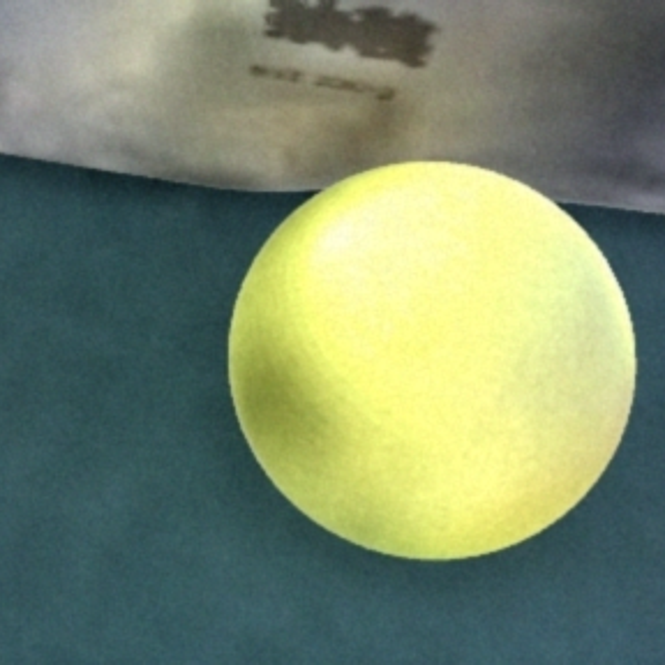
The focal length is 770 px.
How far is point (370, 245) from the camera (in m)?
0.107
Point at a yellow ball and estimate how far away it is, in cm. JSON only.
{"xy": [444, 292], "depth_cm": 10.1}
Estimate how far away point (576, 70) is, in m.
0.148
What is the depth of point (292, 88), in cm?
15.8
